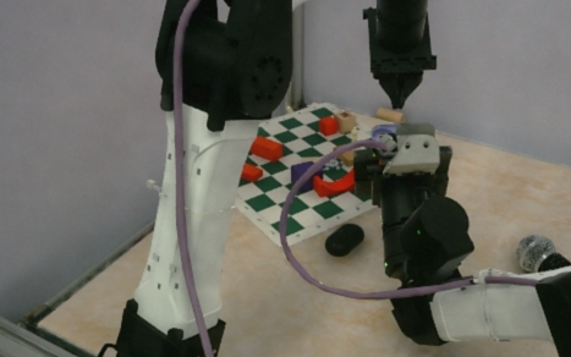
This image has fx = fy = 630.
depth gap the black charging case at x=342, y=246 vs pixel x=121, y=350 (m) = 0.29
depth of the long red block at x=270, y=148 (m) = 1.07
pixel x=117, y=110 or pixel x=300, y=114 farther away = pixel x=300, y=114
